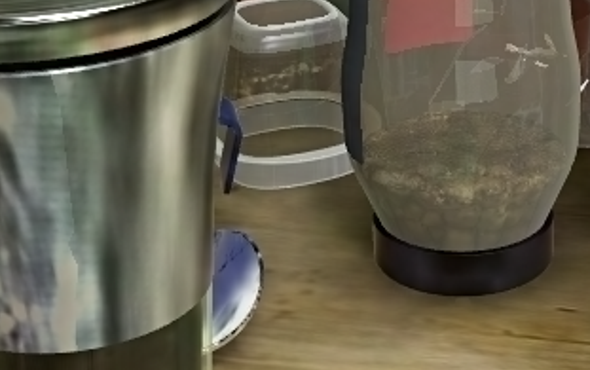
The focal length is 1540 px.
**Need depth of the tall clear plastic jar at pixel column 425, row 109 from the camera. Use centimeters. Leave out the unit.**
49.0

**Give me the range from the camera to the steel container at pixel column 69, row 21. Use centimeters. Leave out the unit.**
22.4

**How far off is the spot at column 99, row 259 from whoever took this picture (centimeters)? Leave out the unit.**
24.7

